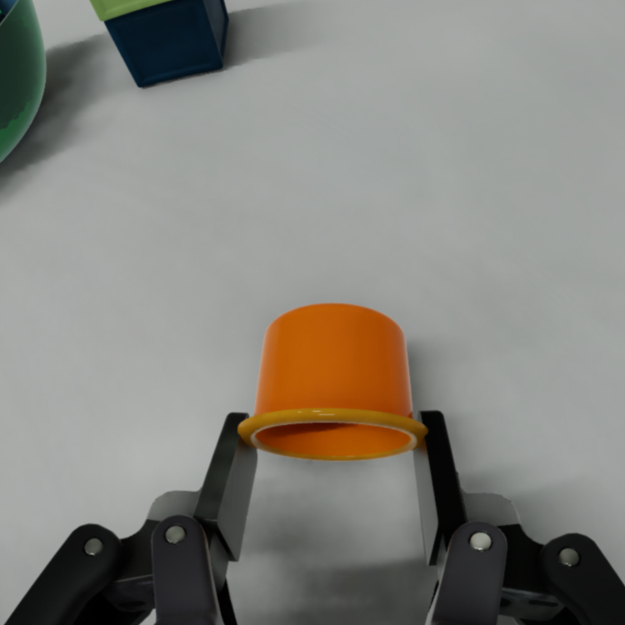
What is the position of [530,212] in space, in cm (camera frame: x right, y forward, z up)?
(9.9, 17.6, 4.7)

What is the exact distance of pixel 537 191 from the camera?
17.9 centimetres

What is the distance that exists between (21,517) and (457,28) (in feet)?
1.185

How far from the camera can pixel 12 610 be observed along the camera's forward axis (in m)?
0.141

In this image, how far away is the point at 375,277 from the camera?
0.173 metres

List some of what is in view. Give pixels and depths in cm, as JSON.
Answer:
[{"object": "dark blue cube", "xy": [153, 46], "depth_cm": 19.5}, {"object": "orange cup", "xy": [339, 402], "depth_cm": 9.4}]

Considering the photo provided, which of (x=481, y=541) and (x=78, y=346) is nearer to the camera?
(x=481, y=541)

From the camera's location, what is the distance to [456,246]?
17.4 cm

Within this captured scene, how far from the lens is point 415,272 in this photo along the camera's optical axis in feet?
0.564

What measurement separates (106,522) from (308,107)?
21.7 centimetres

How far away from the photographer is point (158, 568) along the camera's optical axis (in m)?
0.071

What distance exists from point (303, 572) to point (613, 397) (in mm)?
145

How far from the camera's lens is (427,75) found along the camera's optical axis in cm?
20.6

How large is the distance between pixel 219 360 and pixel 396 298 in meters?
0.075

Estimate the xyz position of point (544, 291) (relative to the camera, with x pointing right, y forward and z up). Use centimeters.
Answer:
(9.8, 16.4, 1.0)

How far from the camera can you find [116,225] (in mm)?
194

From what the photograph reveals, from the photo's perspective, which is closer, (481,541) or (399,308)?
(481,541)

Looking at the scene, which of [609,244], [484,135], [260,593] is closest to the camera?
[260,593]
